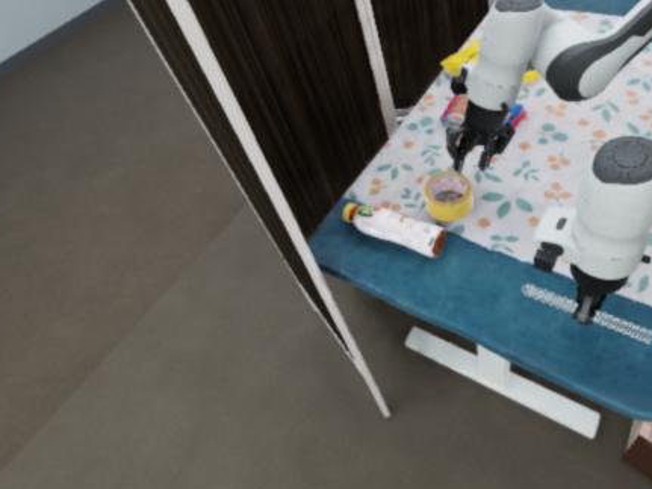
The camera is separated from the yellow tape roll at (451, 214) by 37.0 inches.
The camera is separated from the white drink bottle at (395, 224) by 36.4 inches.
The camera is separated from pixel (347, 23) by 45.6 inches.
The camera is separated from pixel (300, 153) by 52.4 inches.
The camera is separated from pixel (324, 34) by 45.1 inches.
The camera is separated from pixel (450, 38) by 69.0 inches.
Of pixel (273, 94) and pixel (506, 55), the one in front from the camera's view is pixel (506, 55).
